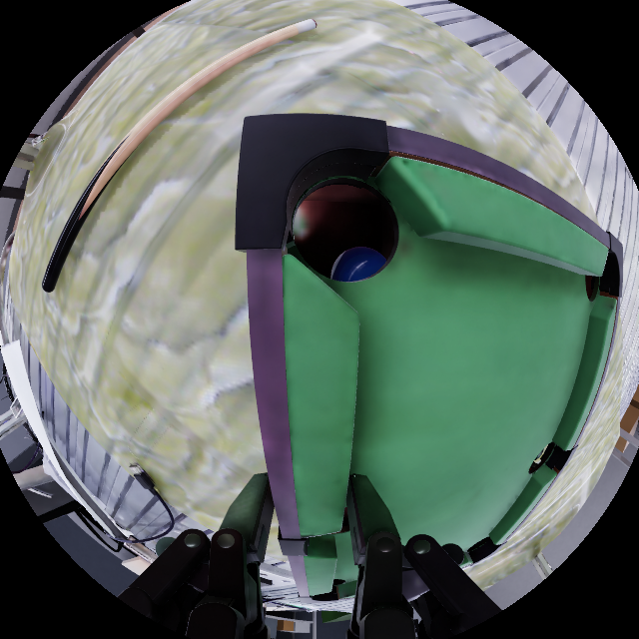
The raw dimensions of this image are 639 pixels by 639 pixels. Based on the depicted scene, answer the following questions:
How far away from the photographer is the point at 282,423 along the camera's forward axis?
6.3 centimetres

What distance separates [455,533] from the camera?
11.8 cm

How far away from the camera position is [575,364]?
91 mm

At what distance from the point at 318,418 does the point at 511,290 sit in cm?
9.3

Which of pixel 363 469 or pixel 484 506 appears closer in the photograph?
pixel 363 469

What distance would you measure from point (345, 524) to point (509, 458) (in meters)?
0.142

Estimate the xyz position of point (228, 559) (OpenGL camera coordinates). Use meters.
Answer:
(-0.026, -0.068, -0.039)

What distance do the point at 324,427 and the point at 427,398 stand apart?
0.151 ft

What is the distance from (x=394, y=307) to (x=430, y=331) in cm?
1.7

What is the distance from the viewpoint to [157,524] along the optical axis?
202mm

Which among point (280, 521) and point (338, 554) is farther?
point (338, 554)

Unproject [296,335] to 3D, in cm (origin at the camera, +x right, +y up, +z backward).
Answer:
(-0.6, -0.4, -5.9)

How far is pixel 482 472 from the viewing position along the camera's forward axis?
0.100 meters

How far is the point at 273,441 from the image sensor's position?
6.4 cm

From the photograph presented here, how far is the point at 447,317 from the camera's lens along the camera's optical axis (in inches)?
3.07

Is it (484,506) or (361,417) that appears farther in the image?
(484,506)

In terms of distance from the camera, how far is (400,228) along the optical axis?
71 millimetres
